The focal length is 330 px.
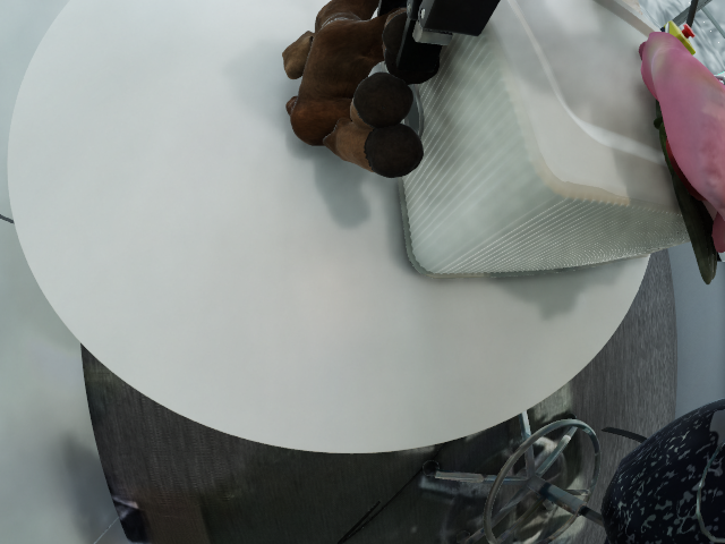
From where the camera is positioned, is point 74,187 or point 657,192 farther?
point 74,187

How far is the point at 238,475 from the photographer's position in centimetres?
89.1

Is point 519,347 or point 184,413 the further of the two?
point 519,347

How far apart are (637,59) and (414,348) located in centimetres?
33.9

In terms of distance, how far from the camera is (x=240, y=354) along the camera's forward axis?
9.24 inches

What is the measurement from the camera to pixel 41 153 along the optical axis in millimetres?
216

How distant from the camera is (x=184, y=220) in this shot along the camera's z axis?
0.788ft

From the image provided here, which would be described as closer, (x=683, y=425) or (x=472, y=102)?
(x=472, y=102)

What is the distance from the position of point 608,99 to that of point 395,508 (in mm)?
1254

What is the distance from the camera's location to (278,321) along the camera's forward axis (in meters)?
0.244

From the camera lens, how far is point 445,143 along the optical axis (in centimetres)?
18.8

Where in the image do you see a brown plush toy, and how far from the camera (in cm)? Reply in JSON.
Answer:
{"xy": [348, 125], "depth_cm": 20.3}

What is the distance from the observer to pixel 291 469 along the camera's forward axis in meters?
0.928

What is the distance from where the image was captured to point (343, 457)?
965mm

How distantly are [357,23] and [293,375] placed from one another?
26.6cm

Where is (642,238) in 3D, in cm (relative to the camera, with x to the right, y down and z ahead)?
(22.6, -2.7, 19.7)

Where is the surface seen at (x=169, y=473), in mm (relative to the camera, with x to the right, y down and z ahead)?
(-658, 685, 843)

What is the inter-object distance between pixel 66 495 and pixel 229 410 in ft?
3.386
